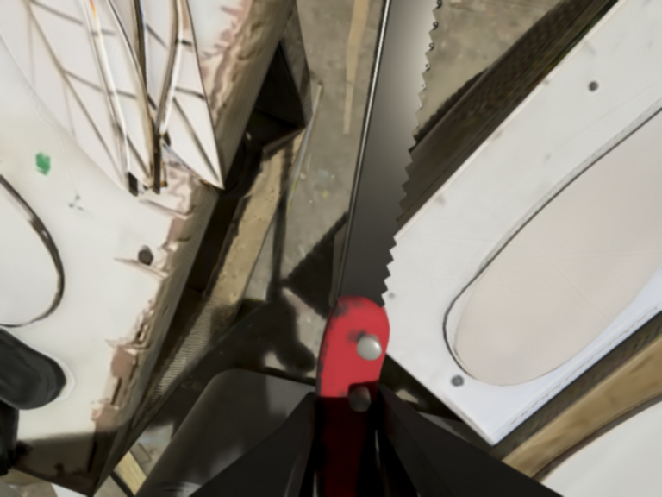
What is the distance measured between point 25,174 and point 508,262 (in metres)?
0.251

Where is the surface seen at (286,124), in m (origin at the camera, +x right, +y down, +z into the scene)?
(-0.058, -0.162, 0.437)

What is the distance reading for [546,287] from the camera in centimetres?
16.7

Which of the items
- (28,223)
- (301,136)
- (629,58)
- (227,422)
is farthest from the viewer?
(301,136)

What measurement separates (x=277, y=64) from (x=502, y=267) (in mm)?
190

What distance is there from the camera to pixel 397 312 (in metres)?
0.175

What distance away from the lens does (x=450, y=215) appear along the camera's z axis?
165 mm

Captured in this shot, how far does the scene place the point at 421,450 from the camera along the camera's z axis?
67mm

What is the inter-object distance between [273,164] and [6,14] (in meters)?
0.301

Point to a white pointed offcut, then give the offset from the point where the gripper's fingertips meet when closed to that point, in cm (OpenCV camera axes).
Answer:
(190,122), offset (-7.4, -11.7, 4.4)

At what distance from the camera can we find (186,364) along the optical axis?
321 millimetres

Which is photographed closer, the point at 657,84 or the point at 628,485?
the point at 657,84

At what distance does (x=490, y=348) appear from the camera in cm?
17.4

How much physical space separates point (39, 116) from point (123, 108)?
0.176 ft

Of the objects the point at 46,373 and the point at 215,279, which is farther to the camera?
the point at 215,279

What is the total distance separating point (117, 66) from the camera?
150mm

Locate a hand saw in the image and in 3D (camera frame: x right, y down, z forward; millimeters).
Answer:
[377, 223], at (13, -7, 96)

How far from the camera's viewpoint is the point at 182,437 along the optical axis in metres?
0.345

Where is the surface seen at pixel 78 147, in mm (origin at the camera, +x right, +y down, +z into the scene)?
(-129, -52, 171)
